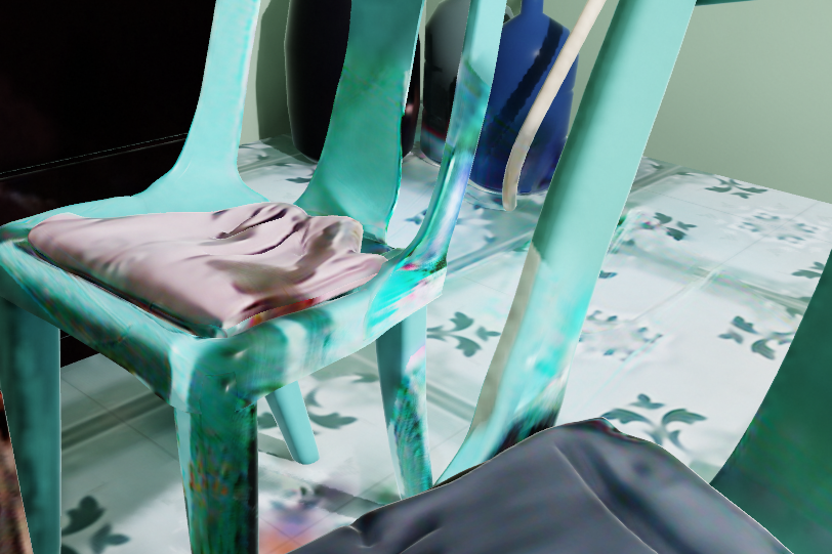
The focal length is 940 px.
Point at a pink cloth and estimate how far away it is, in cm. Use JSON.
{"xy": [153, 252], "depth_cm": 82.2}
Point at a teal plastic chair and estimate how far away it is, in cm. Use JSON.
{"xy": [401, 289], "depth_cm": 88.4}
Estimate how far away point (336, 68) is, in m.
2.32
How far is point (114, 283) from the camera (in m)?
0.80
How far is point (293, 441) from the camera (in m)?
1.28
